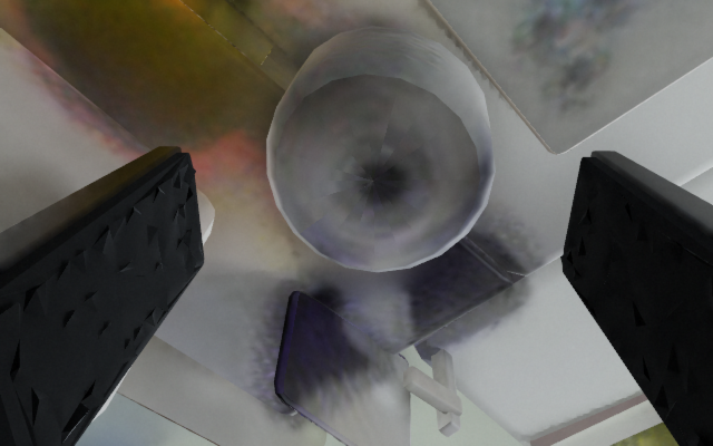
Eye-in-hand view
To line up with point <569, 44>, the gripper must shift right.
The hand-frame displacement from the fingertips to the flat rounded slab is 1 mm to the left, 73 mm down and 34 mm forward.
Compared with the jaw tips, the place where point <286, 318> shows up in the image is lower.
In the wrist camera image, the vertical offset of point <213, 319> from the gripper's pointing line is 57 mm down.
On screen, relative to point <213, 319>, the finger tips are higher.
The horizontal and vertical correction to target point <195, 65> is 44 mm to the left and 22 mm up.
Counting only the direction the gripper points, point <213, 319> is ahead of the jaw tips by 48 mm.
